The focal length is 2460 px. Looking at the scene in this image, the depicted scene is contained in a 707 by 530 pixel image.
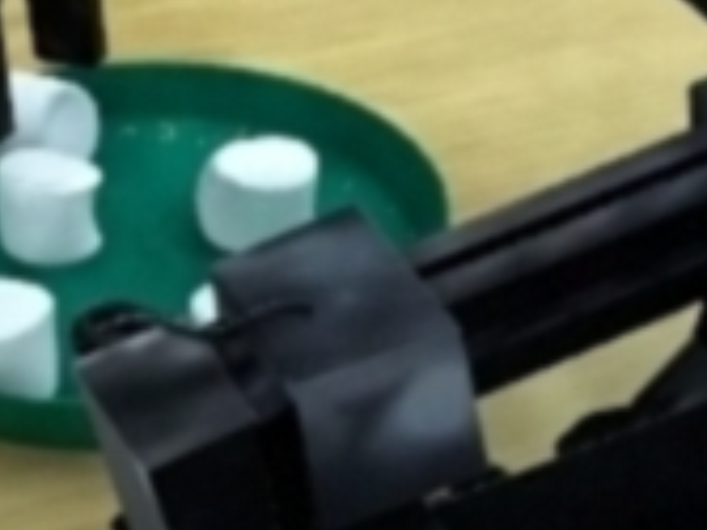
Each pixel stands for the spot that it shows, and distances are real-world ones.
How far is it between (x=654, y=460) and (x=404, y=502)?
76 mm

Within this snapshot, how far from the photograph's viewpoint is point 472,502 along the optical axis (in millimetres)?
523

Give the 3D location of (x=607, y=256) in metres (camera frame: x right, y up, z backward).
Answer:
(0.050, 0.002, -0.485)

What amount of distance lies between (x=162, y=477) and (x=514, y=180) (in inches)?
12.73

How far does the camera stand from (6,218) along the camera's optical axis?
705mm

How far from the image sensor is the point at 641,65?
818mm

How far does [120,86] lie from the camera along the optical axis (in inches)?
30.56

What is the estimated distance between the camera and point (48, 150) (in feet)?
2.357

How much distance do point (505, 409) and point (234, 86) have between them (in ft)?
0.552

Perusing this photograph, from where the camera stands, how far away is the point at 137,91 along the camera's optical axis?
777 millimetres

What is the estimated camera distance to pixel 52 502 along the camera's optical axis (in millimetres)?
624

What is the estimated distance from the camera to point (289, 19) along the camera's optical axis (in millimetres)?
850

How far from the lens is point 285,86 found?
0.766 meters

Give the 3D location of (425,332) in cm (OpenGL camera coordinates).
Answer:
(1.3, -1.3, -46.3)

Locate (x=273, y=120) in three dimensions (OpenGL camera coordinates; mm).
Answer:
(-25, 45, -769)
